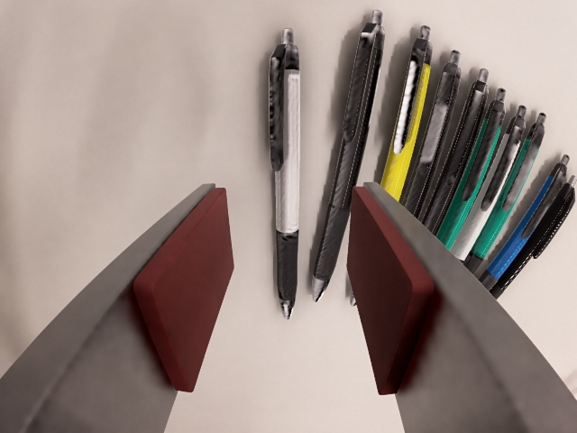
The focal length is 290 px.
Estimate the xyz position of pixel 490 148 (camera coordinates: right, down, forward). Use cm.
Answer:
(9.4, -3.1, 10.9)

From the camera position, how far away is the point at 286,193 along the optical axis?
12.3cm

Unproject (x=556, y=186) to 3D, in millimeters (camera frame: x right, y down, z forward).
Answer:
(152, -17, 114)

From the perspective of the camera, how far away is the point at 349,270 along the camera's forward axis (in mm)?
73

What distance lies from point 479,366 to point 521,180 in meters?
0.14

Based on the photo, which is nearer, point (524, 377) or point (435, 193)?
point (524, 377)

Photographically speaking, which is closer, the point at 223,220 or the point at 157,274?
the point at 157,274

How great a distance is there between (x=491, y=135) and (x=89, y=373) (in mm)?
152

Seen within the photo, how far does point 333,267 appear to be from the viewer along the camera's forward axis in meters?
0.14

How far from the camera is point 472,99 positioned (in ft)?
0.34

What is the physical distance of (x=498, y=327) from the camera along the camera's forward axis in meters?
0.02

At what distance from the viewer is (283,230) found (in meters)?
0.13

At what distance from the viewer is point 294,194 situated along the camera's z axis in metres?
0.12

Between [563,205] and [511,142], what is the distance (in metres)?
0.07

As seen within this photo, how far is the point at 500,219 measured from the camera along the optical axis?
12.5 cm

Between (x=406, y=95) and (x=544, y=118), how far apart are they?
0.293 ft

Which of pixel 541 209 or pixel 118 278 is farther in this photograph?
pixel 541 209
